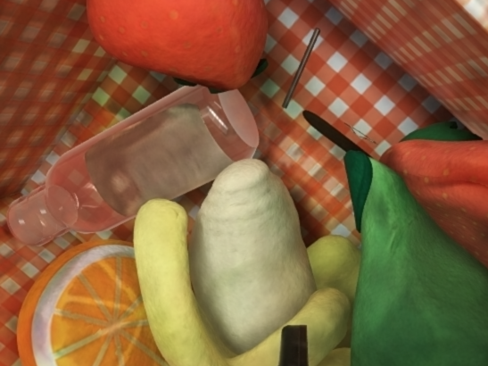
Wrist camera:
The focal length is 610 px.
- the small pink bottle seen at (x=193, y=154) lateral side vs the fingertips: left
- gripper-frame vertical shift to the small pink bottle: 5.0 centimeters up
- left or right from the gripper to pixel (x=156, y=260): left
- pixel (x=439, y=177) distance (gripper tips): 4.8 centimeters
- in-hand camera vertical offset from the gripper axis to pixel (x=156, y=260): 2.3 centimeters up
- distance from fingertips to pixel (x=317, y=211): 7.2 centimeters
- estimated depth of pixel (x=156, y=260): 17.2 centimeters
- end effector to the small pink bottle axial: 3.4 centimeters
